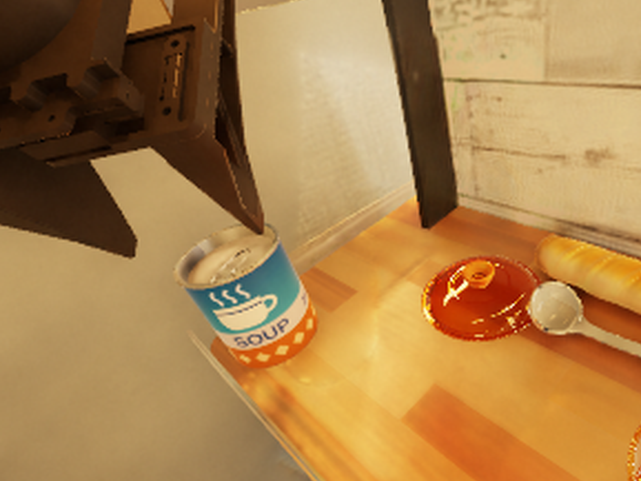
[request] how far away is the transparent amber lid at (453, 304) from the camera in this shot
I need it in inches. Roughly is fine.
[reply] ~10 in
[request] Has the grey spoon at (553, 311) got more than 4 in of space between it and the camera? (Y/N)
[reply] Y
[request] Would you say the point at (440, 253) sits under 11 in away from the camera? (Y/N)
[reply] N
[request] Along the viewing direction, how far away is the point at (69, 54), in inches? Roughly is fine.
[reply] ~6 in
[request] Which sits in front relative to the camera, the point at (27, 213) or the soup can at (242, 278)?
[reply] the point at (27, 213)
